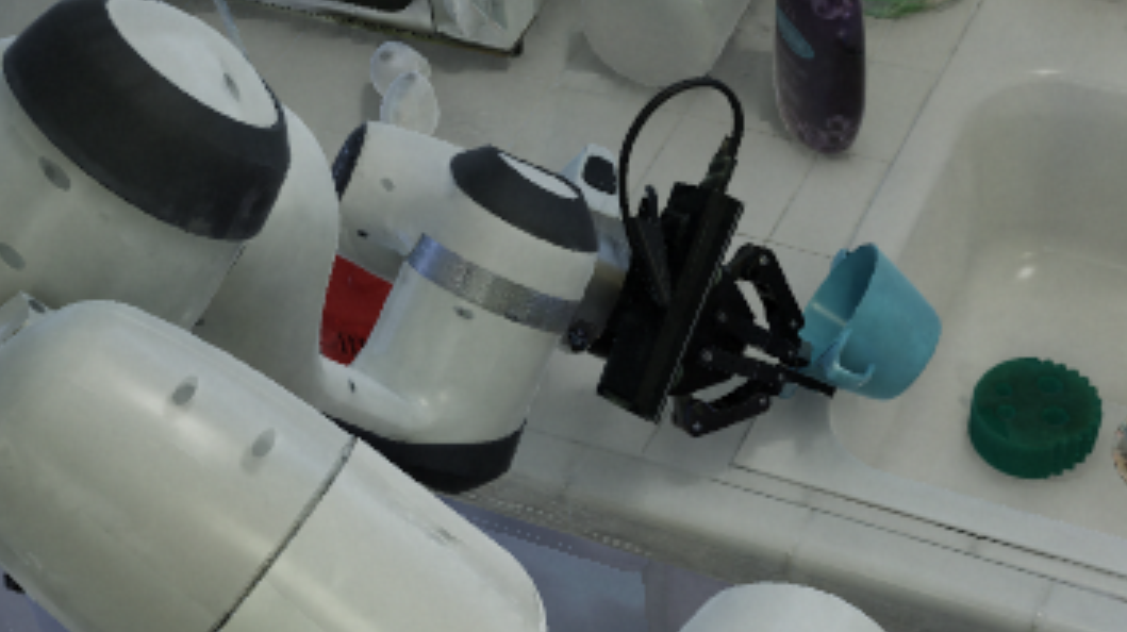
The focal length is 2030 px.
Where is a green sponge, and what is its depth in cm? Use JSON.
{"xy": [1042, 413], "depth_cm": 154.6}
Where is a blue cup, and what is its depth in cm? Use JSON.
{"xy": [898, 330], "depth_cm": 127.1}
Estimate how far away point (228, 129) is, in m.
0.684
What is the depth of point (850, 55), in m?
1.427
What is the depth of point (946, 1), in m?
1.620
